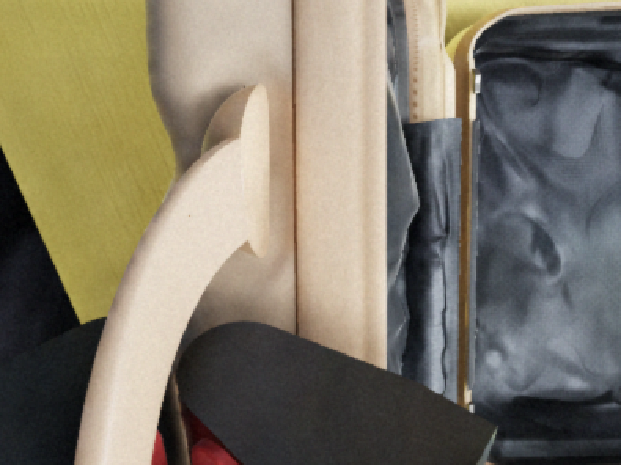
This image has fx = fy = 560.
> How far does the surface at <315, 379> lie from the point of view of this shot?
0.107 m
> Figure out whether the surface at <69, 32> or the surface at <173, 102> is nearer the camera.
the surface at <173, 102>
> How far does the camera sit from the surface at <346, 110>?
0.127 m
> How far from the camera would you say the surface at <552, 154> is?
0.433 m
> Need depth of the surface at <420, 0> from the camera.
0.309 m
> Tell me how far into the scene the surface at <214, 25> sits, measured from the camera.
0.137 m
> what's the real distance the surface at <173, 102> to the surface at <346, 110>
0.051 m
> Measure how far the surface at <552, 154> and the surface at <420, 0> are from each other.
0.183 m
